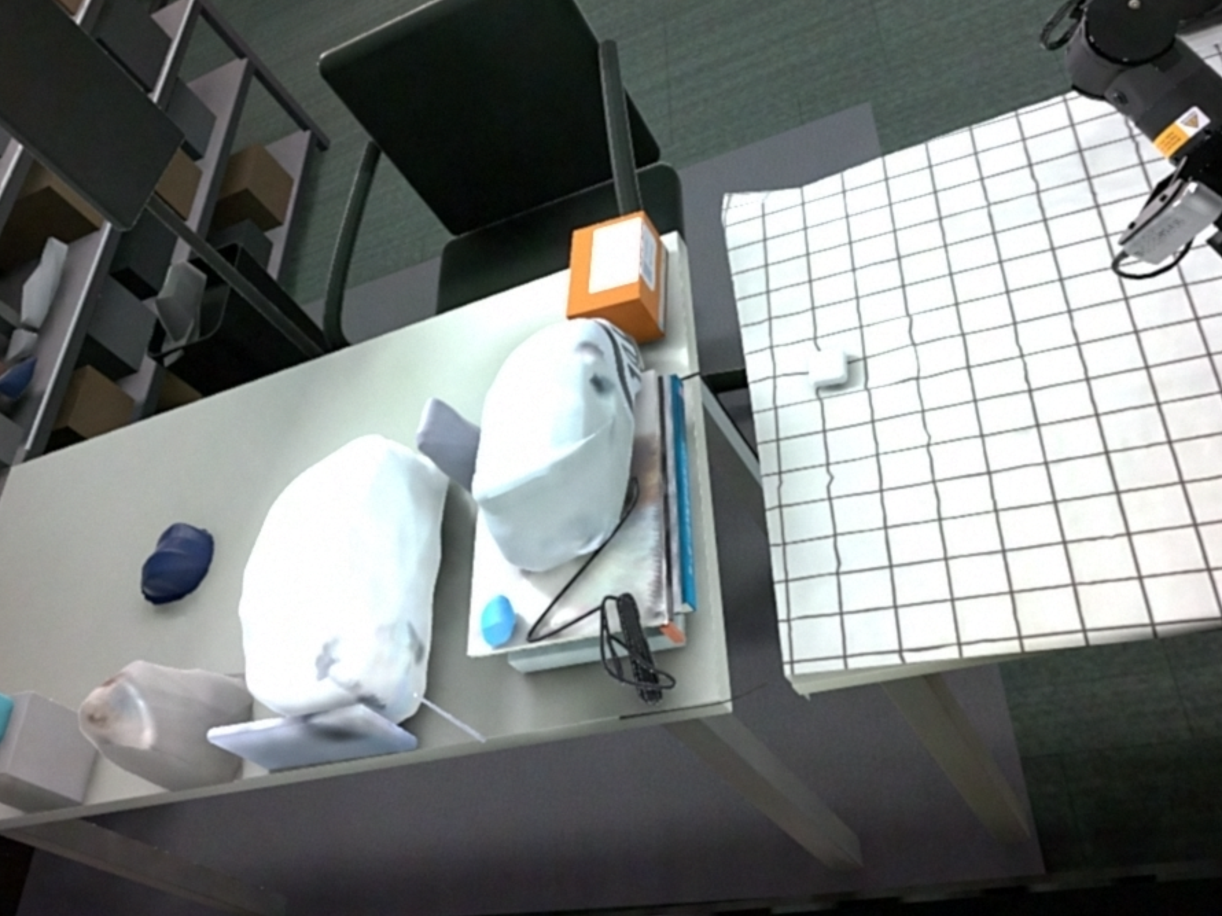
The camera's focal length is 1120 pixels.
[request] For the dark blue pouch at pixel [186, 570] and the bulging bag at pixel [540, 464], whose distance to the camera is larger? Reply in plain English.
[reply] The dark blue pouch.
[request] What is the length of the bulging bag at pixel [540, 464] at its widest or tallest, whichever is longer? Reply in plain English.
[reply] Estimated 0.27 metres.
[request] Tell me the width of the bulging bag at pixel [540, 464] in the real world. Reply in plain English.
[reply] Approximately 0.16 metres.
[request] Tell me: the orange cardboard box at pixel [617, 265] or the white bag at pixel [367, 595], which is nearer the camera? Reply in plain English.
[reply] The white bag.
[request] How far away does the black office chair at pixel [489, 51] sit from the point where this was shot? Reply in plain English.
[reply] Estimated at 1.80 metres.
